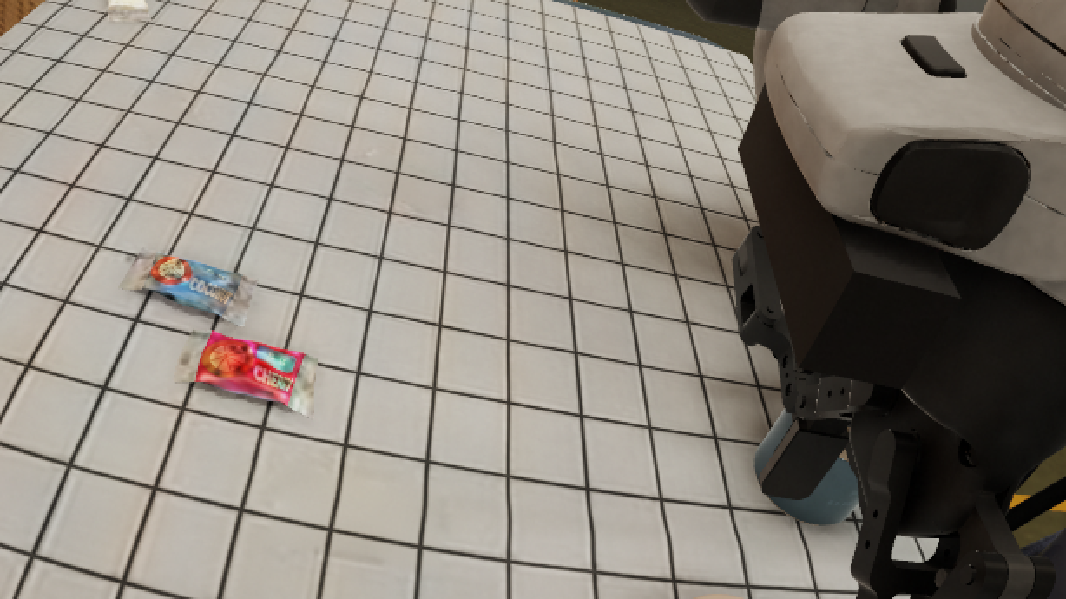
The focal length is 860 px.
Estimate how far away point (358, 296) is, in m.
0.461
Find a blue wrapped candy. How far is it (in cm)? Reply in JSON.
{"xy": [224, 290], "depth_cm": 42.6}
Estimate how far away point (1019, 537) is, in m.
1.402
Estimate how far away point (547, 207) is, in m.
0.585
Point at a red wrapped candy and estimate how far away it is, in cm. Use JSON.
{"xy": [224, 372], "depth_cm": 38.0}
